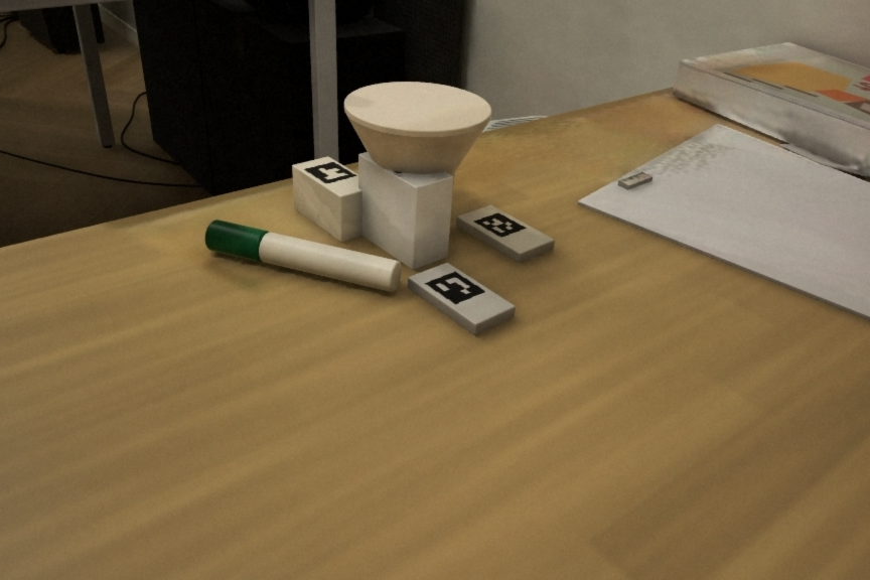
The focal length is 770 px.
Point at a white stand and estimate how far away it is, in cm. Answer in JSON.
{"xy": [419, 143], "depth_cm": 45.2}
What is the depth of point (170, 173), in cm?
211.4
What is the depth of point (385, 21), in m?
1.629
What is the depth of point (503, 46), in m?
1.381
